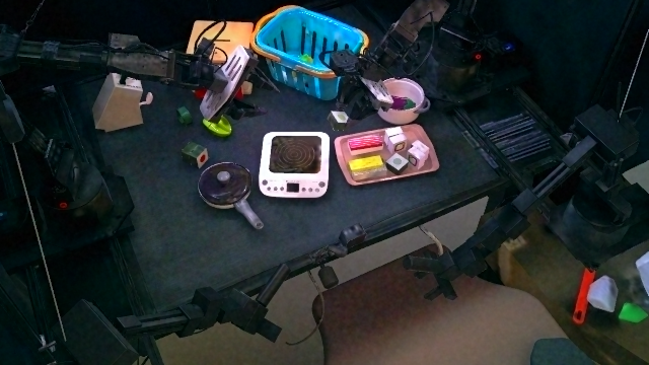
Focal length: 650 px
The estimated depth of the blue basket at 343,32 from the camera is 1.62 metres.
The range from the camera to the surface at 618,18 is 1.29 metres.
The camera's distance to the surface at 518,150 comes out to 1.53 metres.
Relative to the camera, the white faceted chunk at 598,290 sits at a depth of 1.54 metres.
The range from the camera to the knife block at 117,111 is 1.52 metres.
